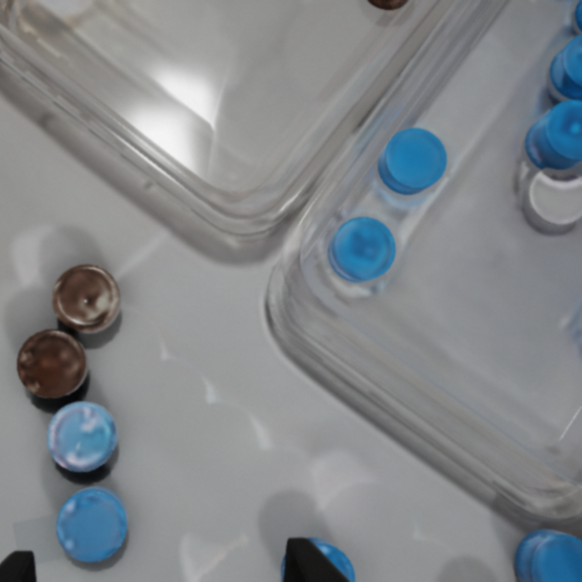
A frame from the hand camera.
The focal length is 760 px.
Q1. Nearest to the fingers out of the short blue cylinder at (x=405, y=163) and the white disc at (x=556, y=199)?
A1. the short blue cylinder

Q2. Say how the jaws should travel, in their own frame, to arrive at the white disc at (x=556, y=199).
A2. 4.7 in to the right; 0.6 in up; 5.5 in forward

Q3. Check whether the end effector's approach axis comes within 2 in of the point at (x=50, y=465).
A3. no

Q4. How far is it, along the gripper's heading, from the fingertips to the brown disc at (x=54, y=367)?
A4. 4.2 in

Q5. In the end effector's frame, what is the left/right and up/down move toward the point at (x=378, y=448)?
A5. 2.5 in to the right; 2.1 in down

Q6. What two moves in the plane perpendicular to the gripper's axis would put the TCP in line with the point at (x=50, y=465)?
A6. 1.4 in to the left; 2.2 in down

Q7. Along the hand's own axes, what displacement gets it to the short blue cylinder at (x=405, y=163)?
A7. 2.8 in to the right; 1.0 in up; 5.5 in forward

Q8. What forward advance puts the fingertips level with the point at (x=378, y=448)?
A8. 4.2 in

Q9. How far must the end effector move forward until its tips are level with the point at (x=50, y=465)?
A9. 4.0 in

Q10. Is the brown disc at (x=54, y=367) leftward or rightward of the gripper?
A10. left

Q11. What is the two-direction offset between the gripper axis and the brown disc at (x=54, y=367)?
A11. 1.3 in to the left; 1.0 in down

